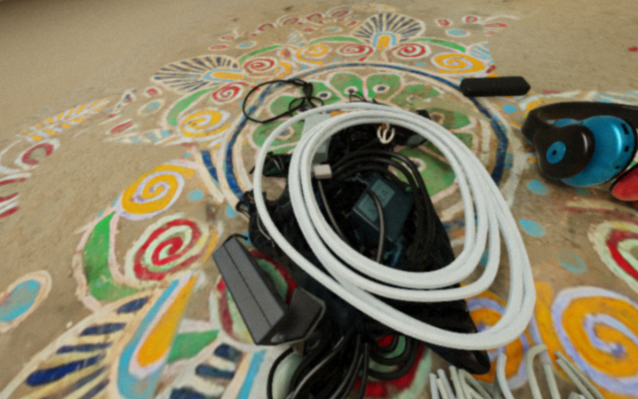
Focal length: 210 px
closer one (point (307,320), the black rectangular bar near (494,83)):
point (307,320)
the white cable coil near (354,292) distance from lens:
138 millimetres
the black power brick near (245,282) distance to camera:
165 millimetres
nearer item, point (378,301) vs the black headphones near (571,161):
point (378,301)
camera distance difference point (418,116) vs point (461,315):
85 millimetres
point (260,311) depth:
149 millimetres
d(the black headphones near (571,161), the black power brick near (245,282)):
343 millimetres
